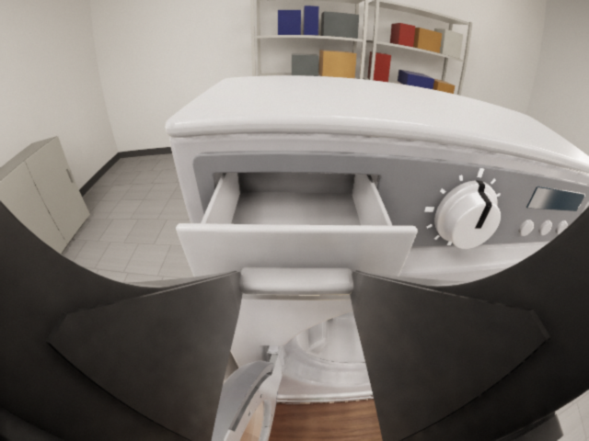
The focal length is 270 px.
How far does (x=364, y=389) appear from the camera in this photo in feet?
1.208

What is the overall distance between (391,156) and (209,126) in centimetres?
9.4

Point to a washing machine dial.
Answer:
[473,216]

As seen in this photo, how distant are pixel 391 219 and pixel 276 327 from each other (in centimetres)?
13.3

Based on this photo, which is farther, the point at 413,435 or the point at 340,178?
the point at 340,178

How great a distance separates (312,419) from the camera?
37.1 centimetres

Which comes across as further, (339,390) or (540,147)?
(339,390)

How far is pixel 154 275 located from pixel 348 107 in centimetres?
186.1

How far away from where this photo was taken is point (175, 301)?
0.163ft

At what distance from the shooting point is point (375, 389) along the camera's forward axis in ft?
0.235

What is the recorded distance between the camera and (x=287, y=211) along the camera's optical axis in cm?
17.3

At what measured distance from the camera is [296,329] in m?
0.217

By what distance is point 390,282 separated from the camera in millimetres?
66

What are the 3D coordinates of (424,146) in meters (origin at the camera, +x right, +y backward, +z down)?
(0.070, -0.128, -0.040)

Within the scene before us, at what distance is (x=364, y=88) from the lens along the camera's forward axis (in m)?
0.183

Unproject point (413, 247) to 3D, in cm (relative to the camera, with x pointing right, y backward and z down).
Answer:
(8.5, -17.7, 1.9)

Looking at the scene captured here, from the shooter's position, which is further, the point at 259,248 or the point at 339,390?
the point at 339,390

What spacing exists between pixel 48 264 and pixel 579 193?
0.301m
